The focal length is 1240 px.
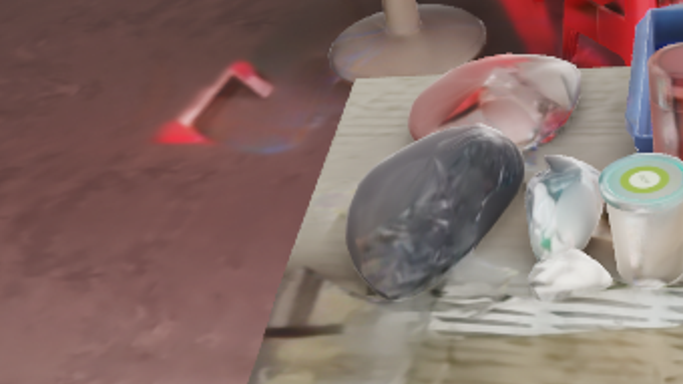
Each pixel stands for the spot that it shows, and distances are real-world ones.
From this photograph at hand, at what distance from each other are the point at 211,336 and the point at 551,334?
1.237m

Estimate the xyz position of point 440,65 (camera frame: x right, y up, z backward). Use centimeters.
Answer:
(23.3, 29.6, -289.4)

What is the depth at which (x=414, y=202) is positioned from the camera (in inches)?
46.46

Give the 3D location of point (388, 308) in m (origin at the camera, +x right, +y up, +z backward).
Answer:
(0.045, -0.111, -1.178)

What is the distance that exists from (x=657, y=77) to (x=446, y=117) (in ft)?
1.071

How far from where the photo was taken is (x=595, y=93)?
144.6 cm

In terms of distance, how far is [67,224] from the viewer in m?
2.688

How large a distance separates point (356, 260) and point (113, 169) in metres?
1.729

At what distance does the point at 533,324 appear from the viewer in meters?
1.119

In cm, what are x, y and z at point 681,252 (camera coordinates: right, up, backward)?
(31.4, -5.5, -111.8)

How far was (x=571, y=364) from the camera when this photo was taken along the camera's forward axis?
1065 millimetres

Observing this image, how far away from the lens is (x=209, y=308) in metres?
2.331

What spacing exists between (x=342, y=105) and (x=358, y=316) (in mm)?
1741

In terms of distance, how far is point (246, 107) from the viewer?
297.2 centimetres

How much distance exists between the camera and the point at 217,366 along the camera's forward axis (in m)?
2.183

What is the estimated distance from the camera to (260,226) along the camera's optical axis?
99.65 inches

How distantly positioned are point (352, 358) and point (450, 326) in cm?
9.6

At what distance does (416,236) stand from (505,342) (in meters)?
0.139
